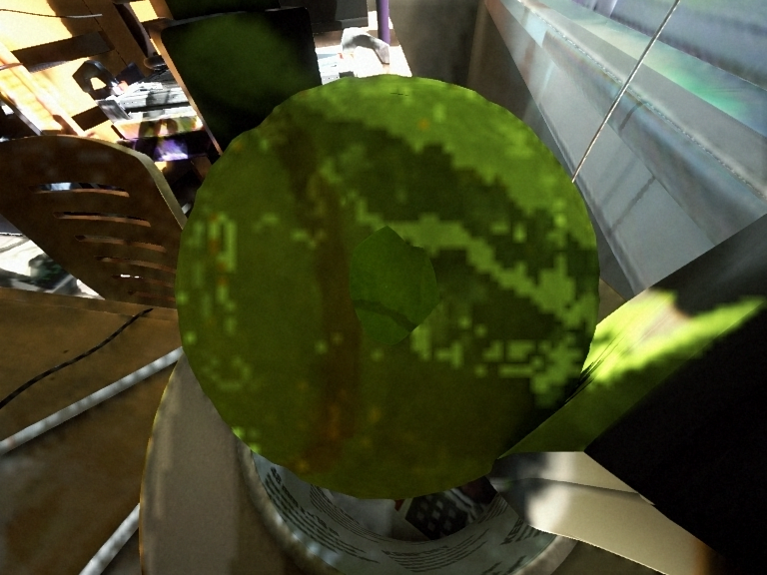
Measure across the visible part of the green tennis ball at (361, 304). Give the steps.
Physical size ≈ 3.9 cm
Edges: (229, 427), (540, 140)
Size in the image = sqrt((540 - 229)^2 + (427 - 140)^2) = 423 px
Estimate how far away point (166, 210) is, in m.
0.283
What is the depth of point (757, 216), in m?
0.103
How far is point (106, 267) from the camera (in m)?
0.450
